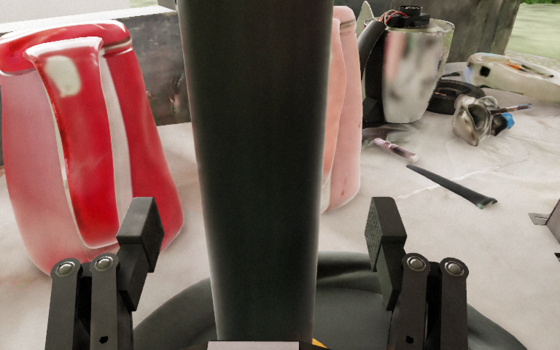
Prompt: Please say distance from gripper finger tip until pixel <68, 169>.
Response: 251 millimetres

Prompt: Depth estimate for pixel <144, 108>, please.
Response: 418 millimetres

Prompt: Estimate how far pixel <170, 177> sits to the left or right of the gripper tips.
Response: 125 millimetres left

